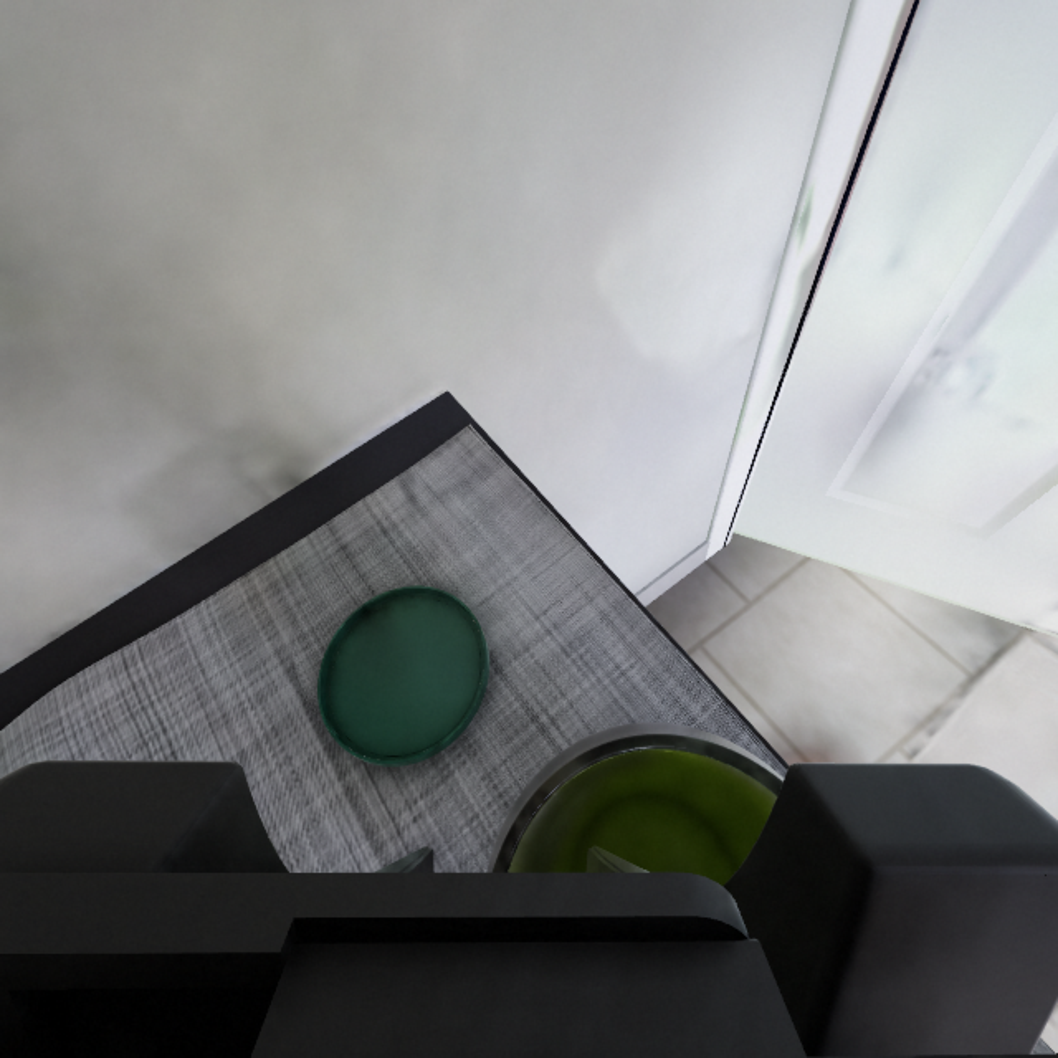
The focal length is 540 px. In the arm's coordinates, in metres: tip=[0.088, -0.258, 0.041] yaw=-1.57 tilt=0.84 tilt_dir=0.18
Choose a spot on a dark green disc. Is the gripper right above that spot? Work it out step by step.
Dark green disc: pixel (381, 675)
Where the gripper would land: (546, 850)
Error right in the picture ≈ -0.086 m
Error up in the picture ≈ 0.074 m
Picture right, in the arm's axes = (cos(yaw), sin(yaw)) = (cos(-1.57), sin(-1.57)) = (0.001, -1.000)
Picture up, in the arm's axes = (-sin(yaw), cos(yaw)) = (1.000, 0.001)
Move = error right * picture right + error up * picture up = -0.086 * (0.001, -1.000) + 0.074 * (1.000, 0.001) = (0.074, 0.086) m
New position = tip + move = (0.088, -0.258) + (0.074, 0.086) = (0.162, -0.172) m
Length of the move = sqrt(0.074^2 + 0.086^2) = 0.113 m
Lined up (within 0.02 m)? 0.113 >= 0.02, so no
